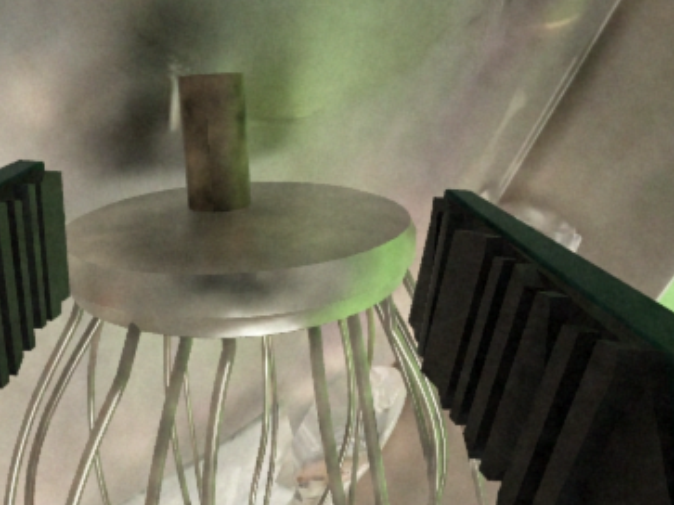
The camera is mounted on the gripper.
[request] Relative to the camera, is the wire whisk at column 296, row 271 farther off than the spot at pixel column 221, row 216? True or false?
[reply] False
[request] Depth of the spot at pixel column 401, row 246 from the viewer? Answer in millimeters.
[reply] 142 millimeters
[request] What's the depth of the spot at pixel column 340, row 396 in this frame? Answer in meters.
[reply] 0.442 meters
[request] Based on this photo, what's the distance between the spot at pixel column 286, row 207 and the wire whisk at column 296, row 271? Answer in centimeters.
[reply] 5.7 centimeters
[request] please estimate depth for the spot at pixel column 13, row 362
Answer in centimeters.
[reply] 5.7 centimeters
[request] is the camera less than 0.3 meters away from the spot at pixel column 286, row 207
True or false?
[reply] True
